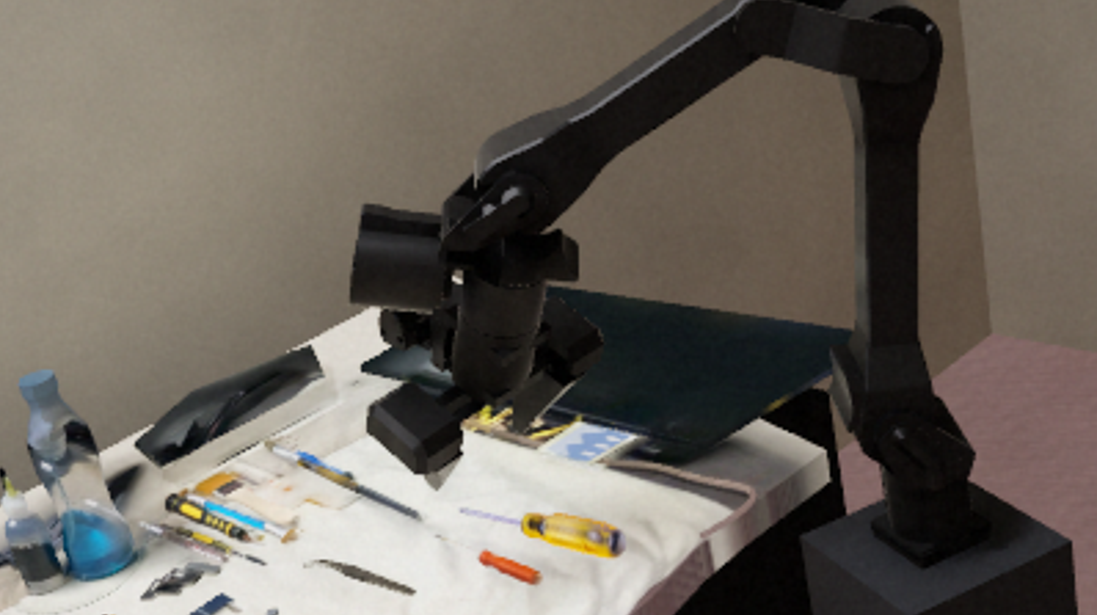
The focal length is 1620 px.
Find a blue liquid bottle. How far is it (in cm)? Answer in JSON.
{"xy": [48, 448], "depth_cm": 133.1}
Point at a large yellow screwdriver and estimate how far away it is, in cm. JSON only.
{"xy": [582, 536], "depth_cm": 125.0}
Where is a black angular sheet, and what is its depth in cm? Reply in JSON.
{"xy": [166, 442], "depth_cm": 151.9}
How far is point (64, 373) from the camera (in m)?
1.761
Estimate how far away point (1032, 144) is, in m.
2.848
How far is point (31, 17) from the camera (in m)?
1.664
